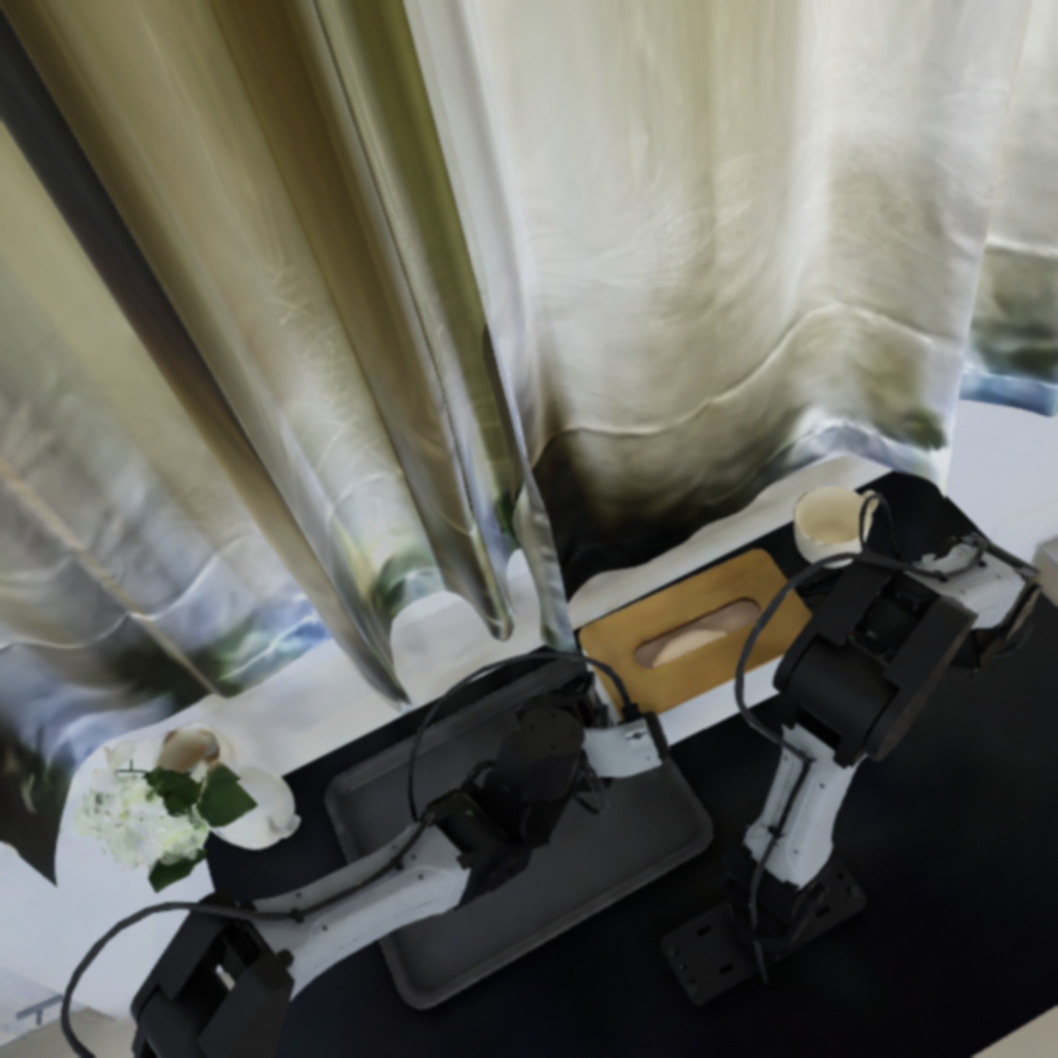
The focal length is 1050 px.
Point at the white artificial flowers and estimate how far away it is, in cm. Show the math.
Location: (147, 834)
Edges: (107, 761), (203, 843)
Span in pixels = √((203 − 107)² + (843 − 761)²) = 126 px
Real span ≈ 11.5 cm
Distance from the camera = focal length × real span ÷ span in pixels = 1050 × 11.5 ÷ 126 = 95.8 cm
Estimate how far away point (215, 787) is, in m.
1.022
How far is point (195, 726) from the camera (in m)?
1.092
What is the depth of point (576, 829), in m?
1.138
